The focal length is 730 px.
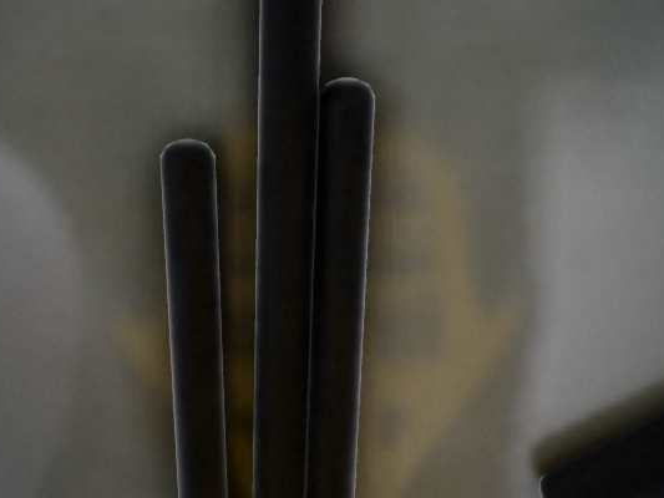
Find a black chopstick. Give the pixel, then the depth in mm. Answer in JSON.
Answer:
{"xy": [334, 288], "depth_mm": 64}

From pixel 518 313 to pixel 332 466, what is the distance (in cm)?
2.4

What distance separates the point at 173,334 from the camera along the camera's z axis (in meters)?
0.065

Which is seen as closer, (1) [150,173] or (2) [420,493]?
(1) [150,173]

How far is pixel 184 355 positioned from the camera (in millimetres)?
66

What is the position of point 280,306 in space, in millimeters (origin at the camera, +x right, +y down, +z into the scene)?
(-5, 5, 64)

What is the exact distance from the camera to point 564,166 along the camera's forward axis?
6.5 cm

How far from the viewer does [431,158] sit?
64 mm

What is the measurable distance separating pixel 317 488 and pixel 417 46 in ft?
0.147

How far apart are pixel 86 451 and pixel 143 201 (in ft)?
0.102

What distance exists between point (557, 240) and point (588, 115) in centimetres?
1.2

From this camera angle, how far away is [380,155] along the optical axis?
63 mm

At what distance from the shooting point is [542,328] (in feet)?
0.240

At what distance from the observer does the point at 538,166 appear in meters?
0.065

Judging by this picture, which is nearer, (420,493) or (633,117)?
(633,117)

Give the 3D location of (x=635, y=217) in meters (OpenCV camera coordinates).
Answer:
(0.028, -0.003, 0.067)

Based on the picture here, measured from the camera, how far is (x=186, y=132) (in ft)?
0.202
